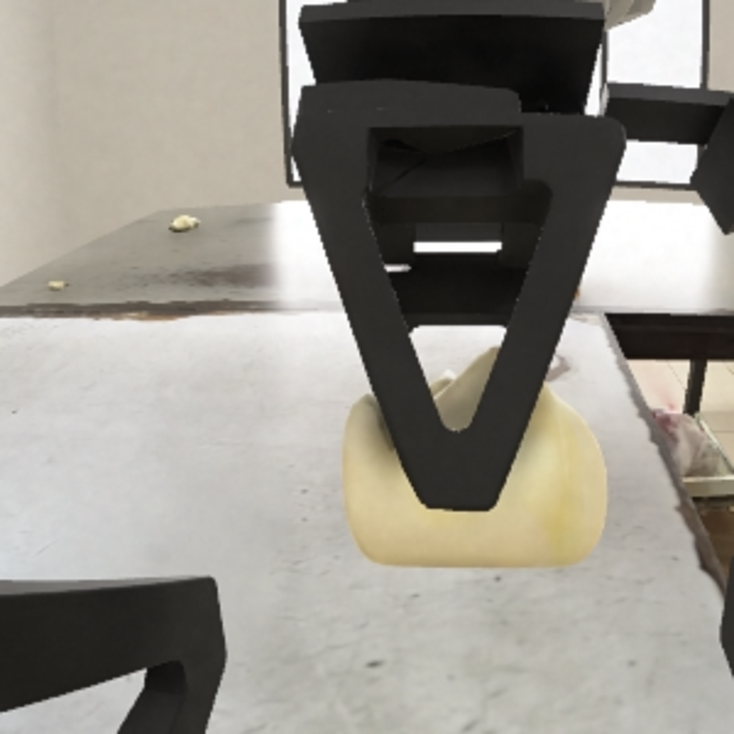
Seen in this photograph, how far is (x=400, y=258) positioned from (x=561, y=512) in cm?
9.4

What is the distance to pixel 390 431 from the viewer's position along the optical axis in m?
0.118

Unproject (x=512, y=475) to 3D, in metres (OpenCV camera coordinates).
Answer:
(0.026, 0.020, 0.114)

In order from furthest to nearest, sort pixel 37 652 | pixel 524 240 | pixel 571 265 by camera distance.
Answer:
pixel 524 240 → pixel 571 265 → pixel 37 652

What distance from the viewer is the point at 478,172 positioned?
0.121 m

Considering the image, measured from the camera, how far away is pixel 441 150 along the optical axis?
12.2 centimetres

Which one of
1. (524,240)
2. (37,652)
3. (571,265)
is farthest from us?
(524,240)

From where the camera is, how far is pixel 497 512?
11.3cm

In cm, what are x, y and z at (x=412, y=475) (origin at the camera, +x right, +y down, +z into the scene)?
(0.8, 2.0, 11.6)

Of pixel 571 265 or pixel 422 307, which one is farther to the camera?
pixel 422 307

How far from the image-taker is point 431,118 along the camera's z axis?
0.115 meters

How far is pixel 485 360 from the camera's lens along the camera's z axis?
126mm

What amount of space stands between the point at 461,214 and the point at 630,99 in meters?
0.071

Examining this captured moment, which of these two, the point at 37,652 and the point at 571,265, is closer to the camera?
the point at 37,652

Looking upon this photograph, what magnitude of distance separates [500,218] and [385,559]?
0.072 m

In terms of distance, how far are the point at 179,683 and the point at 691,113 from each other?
180mm

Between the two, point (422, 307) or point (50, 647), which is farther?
point (422, 307)

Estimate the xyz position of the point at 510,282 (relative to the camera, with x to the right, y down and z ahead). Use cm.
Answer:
(4.1, -2.4, 17.8)

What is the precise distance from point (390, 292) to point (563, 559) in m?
0.065

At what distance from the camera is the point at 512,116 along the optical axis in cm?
11.3

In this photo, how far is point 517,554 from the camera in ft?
0.371

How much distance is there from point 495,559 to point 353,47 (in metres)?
0.111

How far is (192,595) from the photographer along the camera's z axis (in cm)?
7.7
